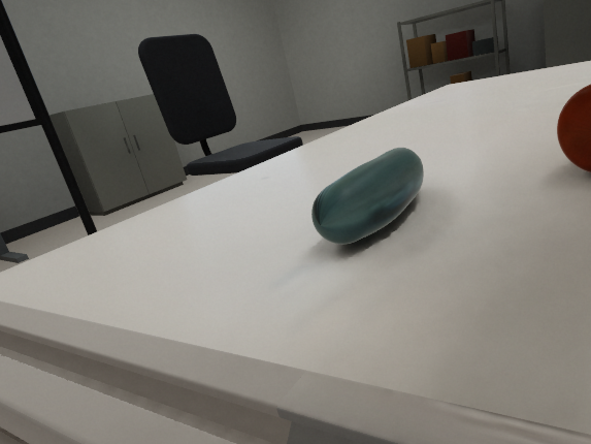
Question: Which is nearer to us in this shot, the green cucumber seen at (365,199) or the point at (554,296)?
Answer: When the green cucumber seen at (365,199) and the point at (554,296) are compared by distance to the camera, the closer is the point at (554,296).

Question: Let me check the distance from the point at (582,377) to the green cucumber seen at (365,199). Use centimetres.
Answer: The vector from the point at (582,377) to the green cucumber seen at (365,199) has a length of 7.9 centimetres.

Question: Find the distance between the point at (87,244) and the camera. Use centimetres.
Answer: From the lens, the point at (87,244) is about 23.0 centimetres away.

